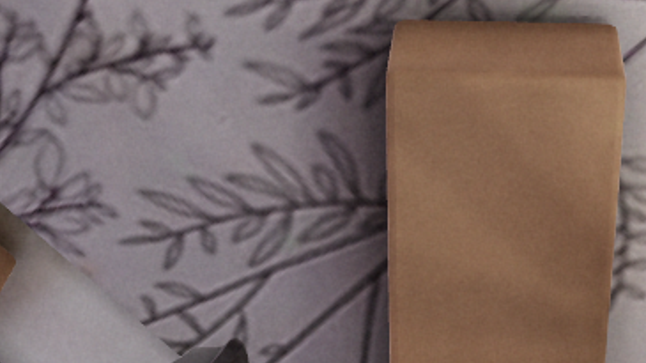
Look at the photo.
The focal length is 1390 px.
Seen from the camera, the tan block at (503, 103) lies at a depth of 146 mm.
The distance between the lens and the point at (7, 162) is 175 mm.
The range from the camera to the point at (338, 248) is 176 mm.
Of the point at (22, 248) and the point at (641, 261), the camera is closer to the point at (641, 261).
Between the point at (340, 153) and the point at (491, 87), the greater distance from the camera belongs to the point at (340, 153).
The depth of the point at (448, 85) is 146 mm.
The vector from the point at (340, 153) to the tan block at (503, 103) has a length of 29 mm.
